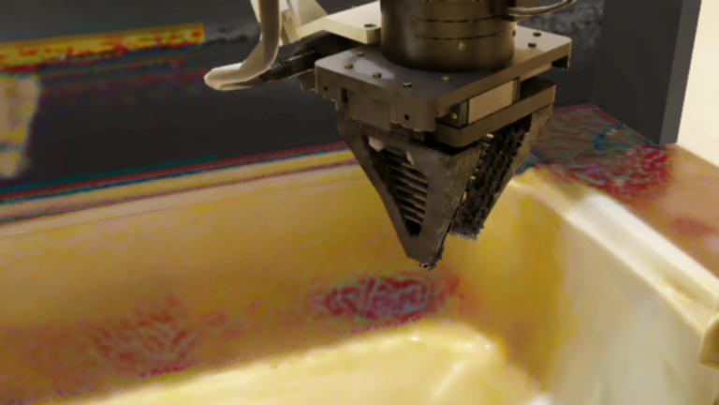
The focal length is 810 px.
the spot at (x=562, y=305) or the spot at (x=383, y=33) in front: The spot at (x=383, y=33).
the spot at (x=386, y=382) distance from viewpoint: 707 mm.
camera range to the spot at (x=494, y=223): 692 mm.
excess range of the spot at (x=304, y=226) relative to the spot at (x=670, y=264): 157 mm.
